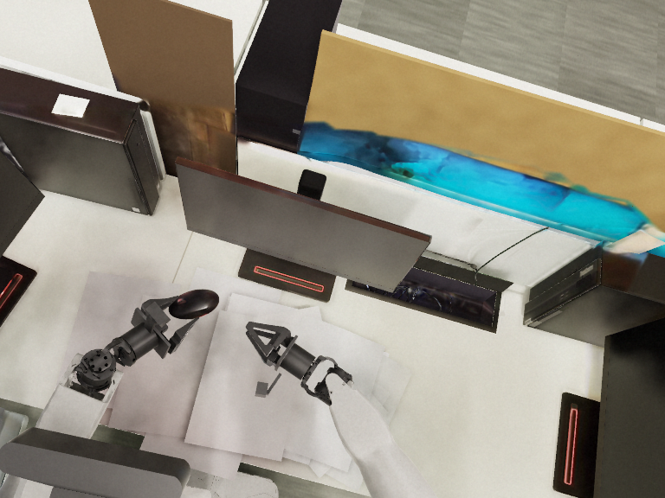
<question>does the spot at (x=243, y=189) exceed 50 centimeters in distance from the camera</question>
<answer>yes</answer>
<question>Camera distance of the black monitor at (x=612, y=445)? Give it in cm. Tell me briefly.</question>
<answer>It's roughly 119.8 centimeters from the lens.</answer>
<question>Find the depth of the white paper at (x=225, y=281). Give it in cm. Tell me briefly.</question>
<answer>It's 137.5 centimeters away.</answer>
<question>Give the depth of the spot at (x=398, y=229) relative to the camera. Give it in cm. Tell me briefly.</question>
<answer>Depth: 104.9 centimeters.</answer>
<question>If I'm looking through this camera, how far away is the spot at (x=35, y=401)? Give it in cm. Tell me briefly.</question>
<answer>122.2 centimeters.</answer>
